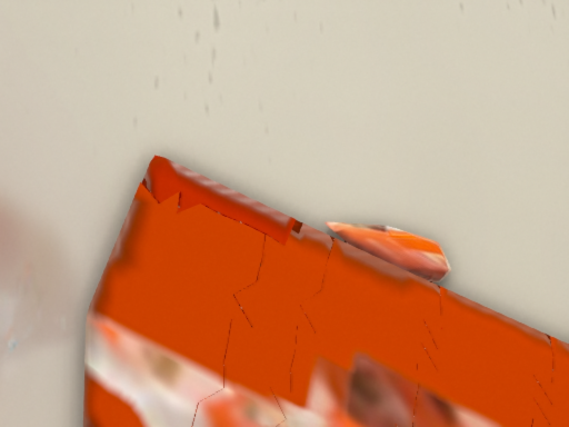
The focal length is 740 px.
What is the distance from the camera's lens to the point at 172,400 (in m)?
0.386

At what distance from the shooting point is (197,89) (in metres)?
0.453

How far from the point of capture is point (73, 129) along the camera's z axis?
43.3cm

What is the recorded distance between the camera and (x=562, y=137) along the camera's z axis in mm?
486

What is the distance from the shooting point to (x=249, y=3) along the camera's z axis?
18.75 inches

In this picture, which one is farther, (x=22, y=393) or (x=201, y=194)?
(x=201, y=194)

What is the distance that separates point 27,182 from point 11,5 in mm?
114

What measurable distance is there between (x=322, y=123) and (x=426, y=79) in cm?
7.8

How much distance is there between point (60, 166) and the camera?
426 mm

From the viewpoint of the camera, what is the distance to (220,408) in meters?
0.388

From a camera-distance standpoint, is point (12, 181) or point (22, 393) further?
point (12, 181)

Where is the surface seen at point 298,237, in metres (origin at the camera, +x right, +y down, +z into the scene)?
(0.008, 0.014, 0.422)

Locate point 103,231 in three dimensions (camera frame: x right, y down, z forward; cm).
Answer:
(-10.2, 1.0, 41.9)

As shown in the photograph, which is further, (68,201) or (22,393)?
(68,201)

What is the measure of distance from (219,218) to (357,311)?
9.3 cm

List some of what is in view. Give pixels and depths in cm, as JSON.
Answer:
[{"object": "orange packet", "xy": [270, 343], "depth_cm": 40.1}]

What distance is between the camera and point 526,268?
0.455 metres

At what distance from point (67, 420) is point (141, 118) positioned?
17.6cm
